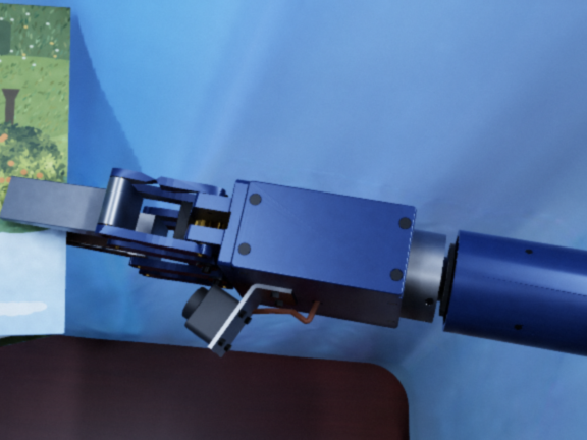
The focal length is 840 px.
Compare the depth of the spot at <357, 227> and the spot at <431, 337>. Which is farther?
the spot at <431, 337>

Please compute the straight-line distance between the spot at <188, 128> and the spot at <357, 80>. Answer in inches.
around 4.9 in

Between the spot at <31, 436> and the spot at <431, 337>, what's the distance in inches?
around 17.5 in

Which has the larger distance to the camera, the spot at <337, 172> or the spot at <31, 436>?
the spot at <31, 436>

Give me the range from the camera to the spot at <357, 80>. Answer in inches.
around 21.5 in

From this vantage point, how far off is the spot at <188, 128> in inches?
around 19.2 in

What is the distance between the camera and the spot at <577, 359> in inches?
around 25.8 in

